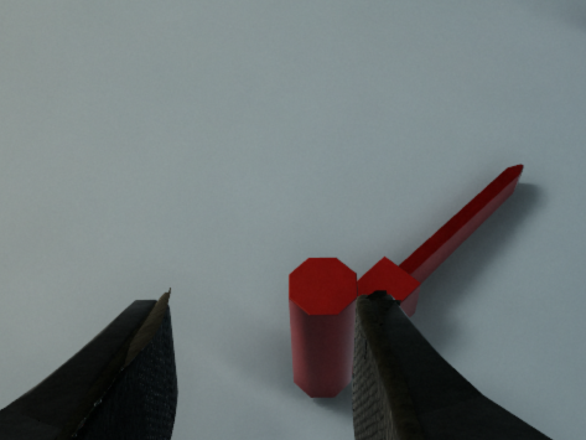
The depth of the surface at (83, 403) is 0.088 metres.
The estimated depth of the red toy at (316, 322) from the camera is 0.143 metres.
distance from the surface at (68, 270) to the red toy at (316, 322) is roughly 0.089 metres
